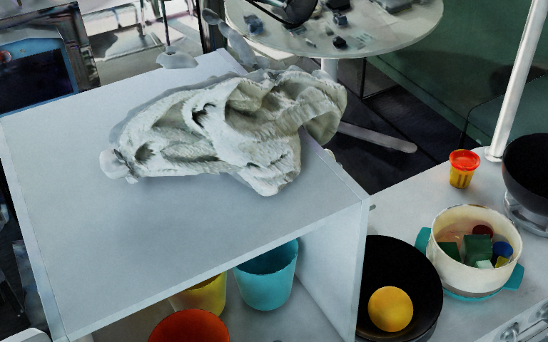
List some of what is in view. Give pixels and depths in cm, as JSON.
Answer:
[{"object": "small yellow container", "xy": [460, 177], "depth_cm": 95.9}, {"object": "towel", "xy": [201, 124], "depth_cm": 46.1}, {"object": "teal ring", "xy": [514, 281], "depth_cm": 80.2}, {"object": "yellow ball", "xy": [392, 315], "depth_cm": 75.7}]

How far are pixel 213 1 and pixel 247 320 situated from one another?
70.46 inches

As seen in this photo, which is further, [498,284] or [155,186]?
[498,284]

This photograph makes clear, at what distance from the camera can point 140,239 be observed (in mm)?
425

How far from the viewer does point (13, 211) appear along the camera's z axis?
2.130m

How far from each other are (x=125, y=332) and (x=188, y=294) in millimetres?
113

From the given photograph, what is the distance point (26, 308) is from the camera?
216.0 centimetres

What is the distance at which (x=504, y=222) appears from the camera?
81.4cm

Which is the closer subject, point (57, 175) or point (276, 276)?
point (57, 175)

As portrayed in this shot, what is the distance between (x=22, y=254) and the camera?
2.091 meters

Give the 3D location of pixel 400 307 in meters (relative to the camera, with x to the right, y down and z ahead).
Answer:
(0.173, 0.187, 0.759)

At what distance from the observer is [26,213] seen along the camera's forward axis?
0.450m

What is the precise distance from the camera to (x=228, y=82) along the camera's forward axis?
1.483 ft

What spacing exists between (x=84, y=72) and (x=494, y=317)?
1547 millimetres

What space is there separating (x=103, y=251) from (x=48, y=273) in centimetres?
4.1

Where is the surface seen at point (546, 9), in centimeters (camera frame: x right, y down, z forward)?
(40.6, -24.1, 82.9)

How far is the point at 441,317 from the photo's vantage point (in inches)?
31.16

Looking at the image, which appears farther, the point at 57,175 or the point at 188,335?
the point at 188,335
